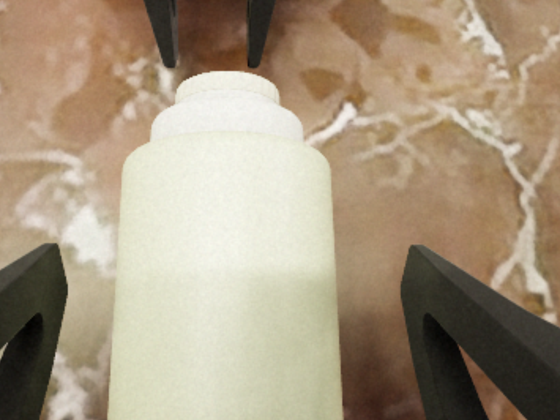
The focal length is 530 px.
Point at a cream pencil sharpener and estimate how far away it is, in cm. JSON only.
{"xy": [251, 218], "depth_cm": 9.7}
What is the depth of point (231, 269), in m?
0.094
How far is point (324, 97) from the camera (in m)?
0.195
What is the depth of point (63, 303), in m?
0.116
